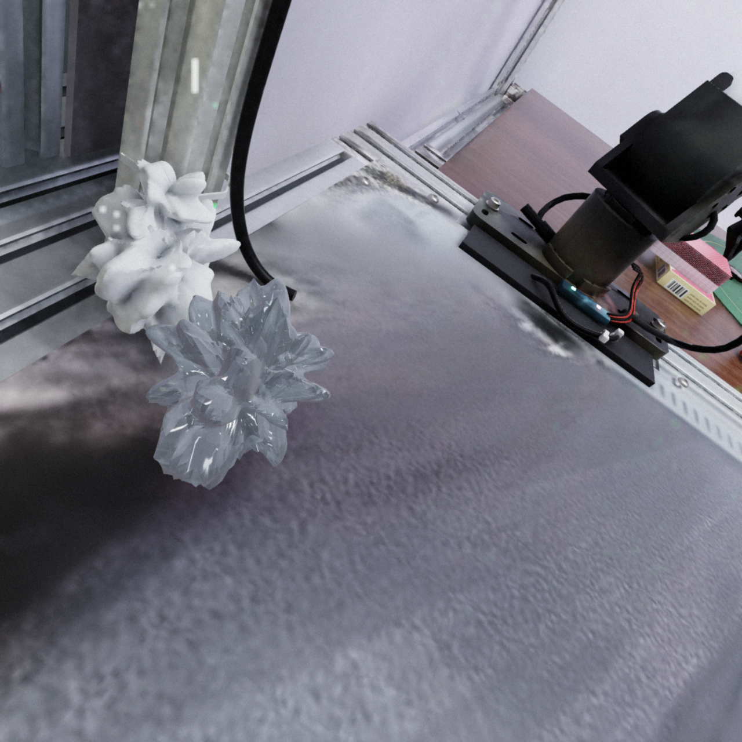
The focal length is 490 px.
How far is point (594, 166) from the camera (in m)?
0.383
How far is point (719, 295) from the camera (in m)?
0.653
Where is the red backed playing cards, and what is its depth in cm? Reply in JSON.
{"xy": [674, 258], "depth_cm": 56.4}
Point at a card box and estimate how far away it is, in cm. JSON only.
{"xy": [684, 288], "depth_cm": 56.1}
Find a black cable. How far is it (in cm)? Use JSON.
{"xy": [266, 60], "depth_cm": 17.2}
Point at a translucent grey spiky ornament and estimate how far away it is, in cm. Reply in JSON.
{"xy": [228, 352], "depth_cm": 13.3}
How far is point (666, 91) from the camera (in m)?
0.955
